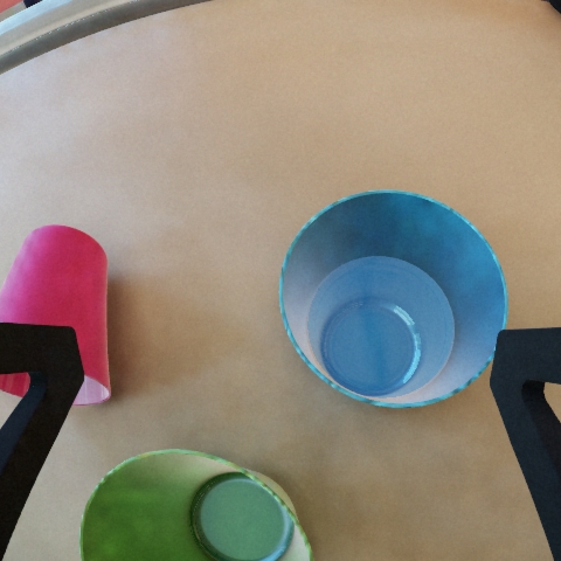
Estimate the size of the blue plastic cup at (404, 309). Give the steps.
Actual size ≈ 7.9 cm
Opposite edges: (312, 217), (474, 379)
Size in pixels = √((474 − 312)² + (379 − 217)²) = 229 px
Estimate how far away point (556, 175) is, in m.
0.249
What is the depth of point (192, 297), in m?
0.214
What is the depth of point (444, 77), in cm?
29.4
